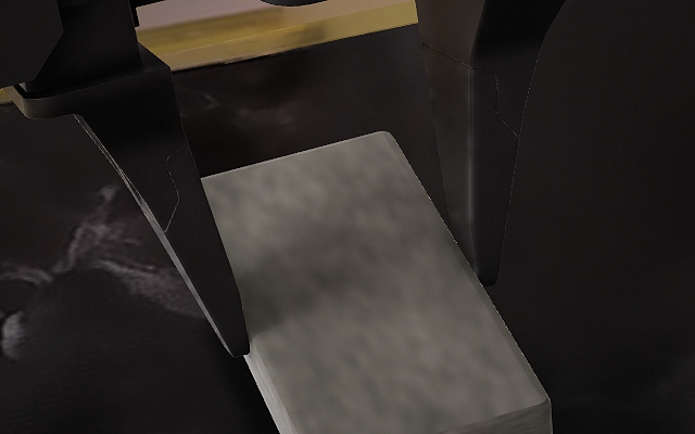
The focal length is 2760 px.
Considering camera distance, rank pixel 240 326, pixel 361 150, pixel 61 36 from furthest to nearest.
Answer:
pixel 361 150, pixel 240 326, pixel 61 36

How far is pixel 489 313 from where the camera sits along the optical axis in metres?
0.582

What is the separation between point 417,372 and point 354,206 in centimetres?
5.9

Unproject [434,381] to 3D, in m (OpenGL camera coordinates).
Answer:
(0.018, -0.034, -0.566)

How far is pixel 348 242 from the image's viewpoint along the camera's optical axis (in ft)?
1.985

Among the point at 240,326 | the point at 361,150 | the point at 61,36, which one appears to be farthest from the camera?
the point at 361,150

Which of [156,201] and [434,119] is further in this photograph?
[434,119]

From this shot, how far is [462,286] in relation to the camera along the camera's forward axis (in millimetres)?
589

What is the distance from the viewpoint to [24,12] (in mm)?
532

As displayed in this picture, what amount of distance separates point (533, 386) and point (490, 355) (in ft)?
0.045

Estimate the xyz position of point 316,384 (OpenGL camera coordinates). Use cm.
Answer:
(-0.6, -3.5, -56.9)

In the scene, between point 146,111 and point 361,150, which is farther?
point 361,150

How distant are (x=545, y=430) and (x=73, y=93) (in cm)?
11.8

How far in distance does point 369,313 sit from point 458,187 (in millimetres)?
34

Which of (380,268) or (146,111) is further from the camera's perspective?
(380,268)

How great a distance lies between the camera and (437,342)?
0.576 m

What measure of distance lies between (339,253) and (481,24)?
0.067 m

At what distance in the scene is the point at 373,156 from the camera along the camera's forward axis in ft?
2.064

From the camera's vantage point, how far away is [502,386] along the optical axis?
1.847 ft

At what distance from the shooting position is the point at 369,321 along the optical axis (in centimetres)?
58.3

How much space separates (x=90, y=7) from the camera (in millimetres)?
545

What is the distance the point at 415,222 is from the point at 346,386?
2.17 inches

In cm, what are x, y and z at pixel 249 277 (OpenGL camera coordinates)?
(-2.1, -1.3, -59.8)
